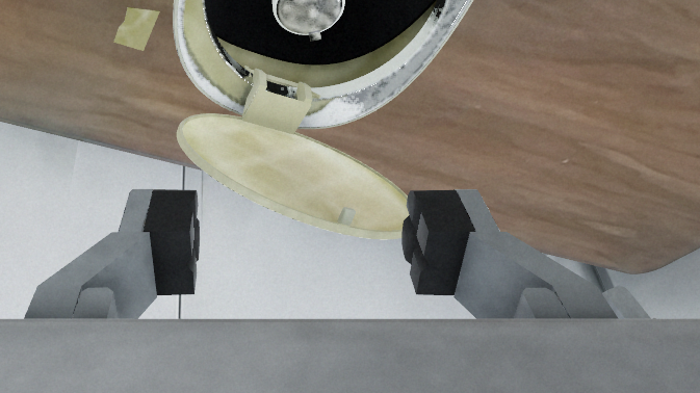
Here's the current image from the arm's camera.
| the cream colored bin at 266,152 to the surface at 406,173 dist | 15.0 inches |
| the surface at 693,226 or the cream colored bin at 266,152 farther away | The surface at 693,226 |
| farther from viewpoint the surface at 533,244 vs the surface at 325,58 | The surface at 533,244 |
| less depth (the surface at 91,5 vs the surface at 406,173) | The surface at 91,5 |
| farther target (the surface at 148,294, the surface at 627,307) | The surface at 627,307 |
